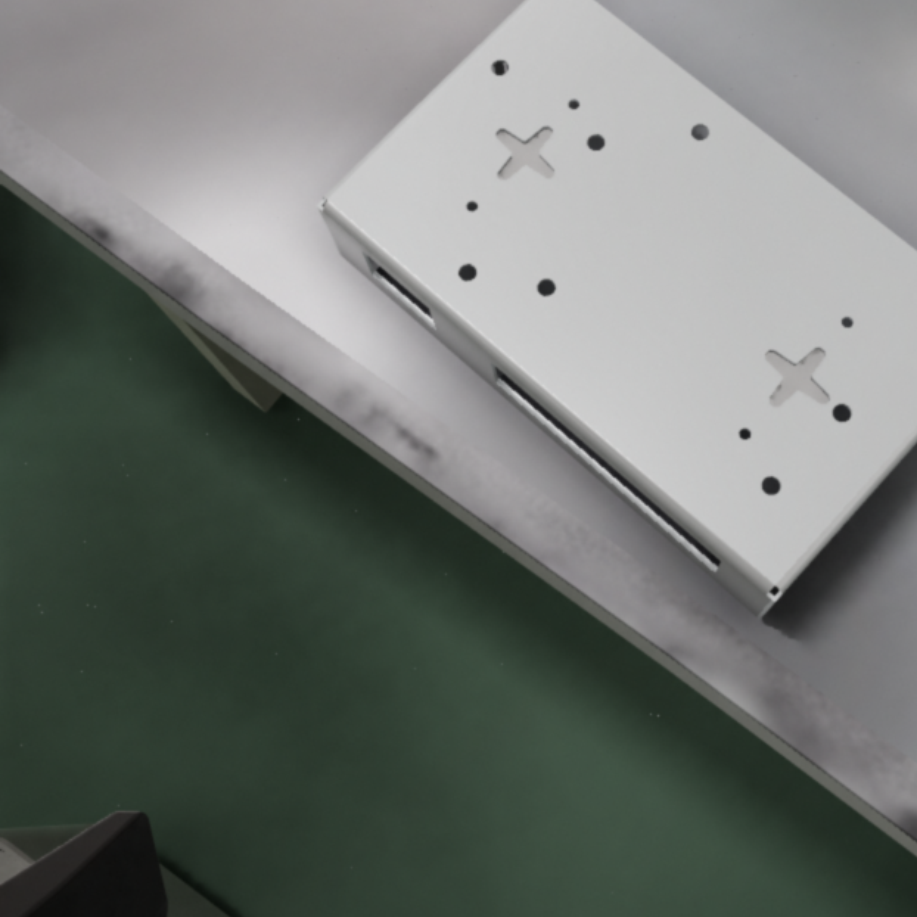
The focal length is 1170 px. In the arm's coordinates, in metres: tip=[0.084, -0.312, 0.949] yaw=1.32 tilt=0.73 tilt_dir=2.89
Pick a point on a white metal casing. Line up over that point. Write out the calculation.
White metal casing: at (703, 267)
Going straight down, the gripper lands at: (605, 801)
Gap right in the image ≈ 0.020 m
Gap up in the image ≈ 0.121 m
Image right, in the arm's axes = (cos(yaw), sin(yaw)) = (cos(1.32), sin(1.32)) = (0.248, 0.969)
Image up, in the arm's axes = (-sin(yaw), cos(yaw)) = (-0.969, 0.248)
Move = gap right * image right + gap up * image up = 0.020 * (0.248, 0.969) + 0.121 * (-0.969, 0.248) = (-0.112, 0.049) m
Target = tip + move = (0.084, -0.312) + (-0.112, 0.049) = (-0.028, -0.263) m
Length of the move = sqrt((-0.112)^2 + 0.049^2) = 0.122 m
Lined up to begin with (within 0.02 m)? 0.122 >= 0.02, so no
